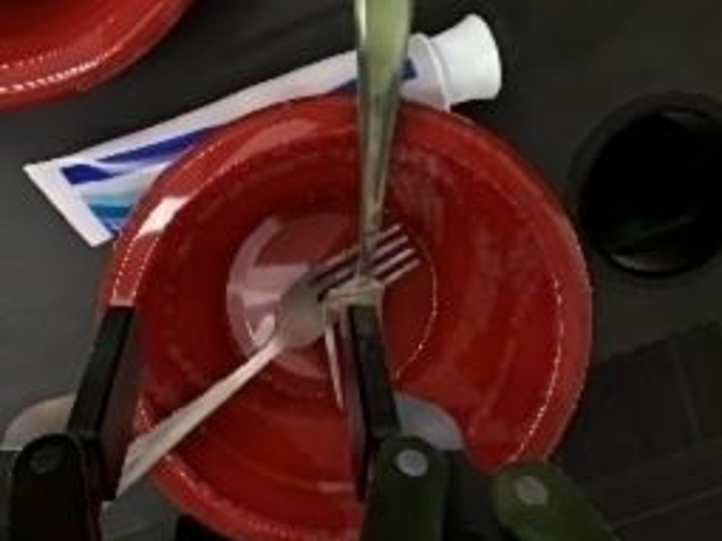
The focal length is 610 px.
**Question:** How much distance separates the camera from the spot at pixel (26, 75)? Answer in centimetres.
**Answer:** 17.4

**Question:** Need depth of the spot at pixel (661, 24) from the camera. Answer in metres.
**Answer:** 0.257

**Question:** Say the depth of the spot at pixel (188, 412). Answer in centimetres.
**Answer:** 22.0

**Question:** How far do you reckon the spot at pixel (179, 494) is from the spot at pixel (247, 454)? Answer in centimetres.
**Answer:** 3.2

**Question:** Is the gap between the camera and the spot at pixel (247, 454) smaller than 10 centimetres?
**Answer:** no

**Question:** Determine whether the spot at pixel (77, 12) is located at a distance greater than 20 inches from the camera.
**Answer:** no

